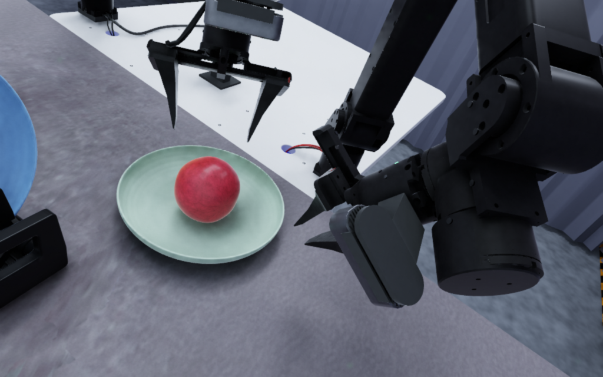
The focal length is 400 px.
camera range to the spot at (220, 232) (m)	0.487
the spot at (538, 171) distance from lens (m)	0.272
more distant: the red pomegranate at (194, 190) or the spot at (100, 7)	spot at (100, 7)
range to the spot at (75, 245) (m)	0.423
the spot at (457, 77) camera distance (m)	2.139
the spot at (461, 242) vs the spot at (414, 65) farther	spot at (414, 65)
